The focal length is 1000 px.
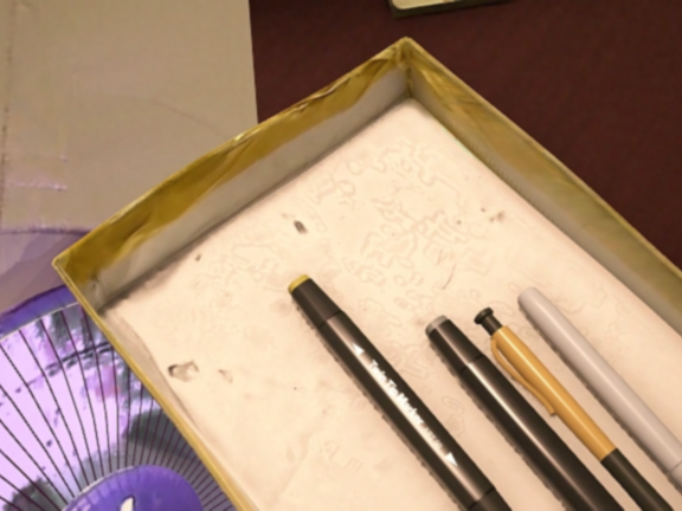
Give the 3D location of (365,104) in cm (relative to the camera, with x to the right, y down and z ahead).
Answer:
(1.2, -7.2, 47.7)

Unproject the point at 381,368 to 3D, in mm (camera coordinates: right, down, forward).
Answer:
(17, 47, 415)

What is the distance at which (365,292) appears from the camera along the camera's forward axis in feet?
1.466

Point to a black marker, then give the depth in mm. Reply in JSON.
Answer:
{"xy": [426, 432], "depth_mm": 401}

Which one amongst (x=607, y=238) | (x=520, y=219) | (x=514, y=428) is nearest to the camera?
(x=514, y=428)

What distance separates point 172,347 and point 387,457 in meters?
0.107

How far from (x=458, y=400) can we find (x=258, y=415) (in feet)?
0.279

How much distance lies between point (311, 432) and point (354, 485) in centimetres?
2.9

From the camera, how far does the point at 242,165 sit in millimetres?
452

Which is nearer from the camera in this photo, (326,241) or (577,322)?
(577,322)

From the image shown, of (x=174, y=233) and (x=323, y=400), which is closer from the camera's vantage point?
(x=323, y=400)

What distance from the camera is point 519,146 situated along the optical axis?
442 mm

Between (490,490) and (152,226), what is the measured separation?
184 mm

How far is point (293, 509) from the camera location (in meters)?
0.404

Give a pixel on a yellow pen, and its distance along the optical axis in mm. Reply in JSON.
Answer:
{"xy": [587, 428], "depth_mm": 406}

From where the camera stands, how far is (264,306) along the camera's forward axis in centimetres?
44.7

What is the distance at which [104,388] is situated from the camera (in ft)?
2.563

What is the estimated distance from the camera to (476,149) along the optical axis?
472mm

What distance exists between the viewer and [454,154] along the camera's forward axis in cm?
47.8

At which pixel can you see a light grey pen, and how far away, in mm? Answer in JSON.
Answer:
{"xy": [555, 329], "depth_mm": 422}
